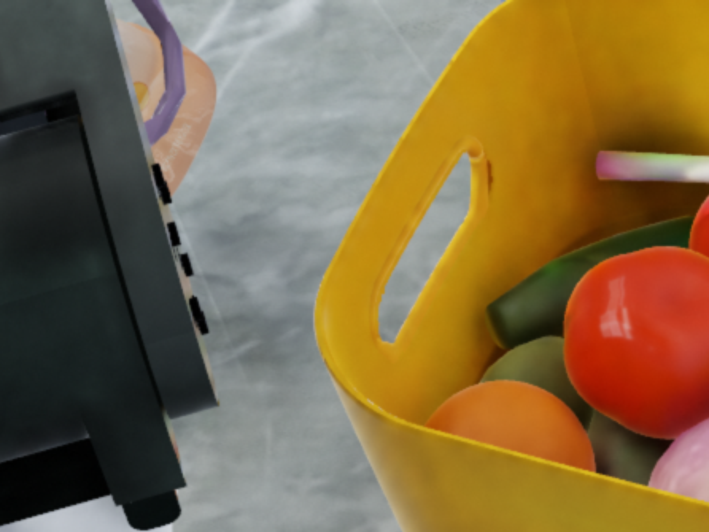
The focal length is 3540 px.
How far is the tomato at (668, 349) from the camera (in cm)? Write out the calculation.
Physical span ≈ 6.1 cm
Edge pixels: (668, 246), (668, 439)
Apparent span = 439 − 246 = 193 px
Distance from the camera = focal length × physical span / apparent span = 3540 × 6.1 / 193 = 111.9 cm
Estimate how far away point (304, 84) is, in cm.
131.3
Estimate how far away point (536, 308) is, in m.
1.165
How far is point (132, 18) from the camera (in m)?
1.350
